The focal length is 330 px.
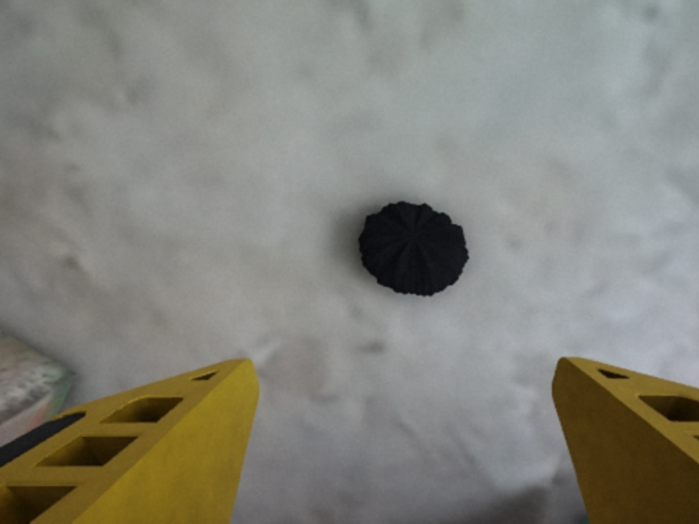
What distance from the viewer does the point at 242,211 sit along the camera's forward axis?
19.3 cm

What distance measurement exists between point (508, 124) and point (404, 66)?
6.3 cm

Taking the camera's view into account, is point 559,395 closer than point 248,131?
Yes

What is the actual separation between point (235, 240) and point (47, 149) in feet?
0.375

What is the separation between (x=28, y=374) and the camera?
212 millimetres

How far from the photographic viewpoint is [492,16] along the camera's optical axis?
6.14 inches

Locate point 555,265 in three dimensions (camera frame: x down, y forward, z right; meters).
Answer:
(0.002, 0.173, 0.118)

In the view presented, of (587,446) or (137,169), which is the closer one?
(587,446)

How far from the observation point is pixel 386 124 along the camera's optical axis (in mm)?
173

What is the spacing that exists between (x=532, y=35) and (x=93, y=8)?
22.5cm

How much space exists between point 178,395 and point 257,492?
202 millimetres

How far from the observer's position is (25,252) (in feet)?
0.709

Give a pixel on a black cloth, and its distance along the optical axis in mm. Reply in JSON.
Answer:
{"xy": [409, 255], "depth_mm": 164}

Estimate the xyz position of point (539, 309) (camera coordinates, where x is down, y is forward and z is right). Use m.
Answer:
(0.027, 0.179, 0.112)

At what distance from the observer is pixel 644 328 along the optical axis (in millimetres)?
172

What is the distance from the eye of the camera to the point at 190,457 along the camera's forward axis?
0.065 meters

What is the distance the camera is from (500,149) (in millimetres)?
166

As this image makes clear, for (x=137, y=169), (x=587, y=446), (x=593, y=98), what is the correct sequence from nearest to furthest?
1. (x=587, y=446)
2. (x=593, y=98)
3. (x=137, y=169)
